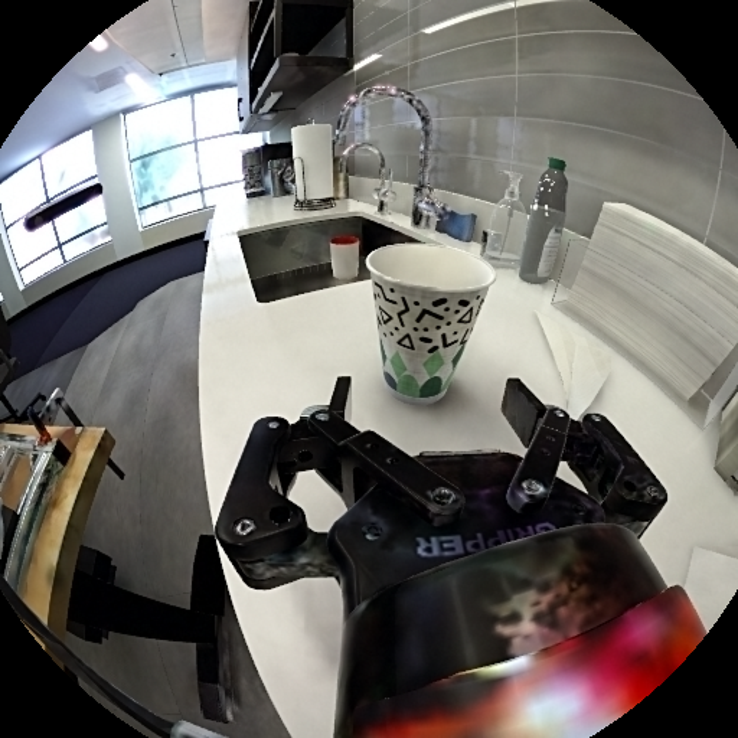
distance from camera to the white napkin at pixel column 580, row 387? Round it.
10 in
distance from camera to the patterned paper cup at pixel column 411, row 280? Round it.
9 in
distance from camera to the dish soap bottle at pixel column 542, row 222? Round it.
15 in
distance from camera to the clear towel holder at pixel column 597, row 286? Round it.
12 in
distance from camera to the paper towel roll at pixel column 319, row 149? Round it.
32 in
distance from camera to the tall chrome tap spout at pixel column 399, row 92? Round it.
19 in
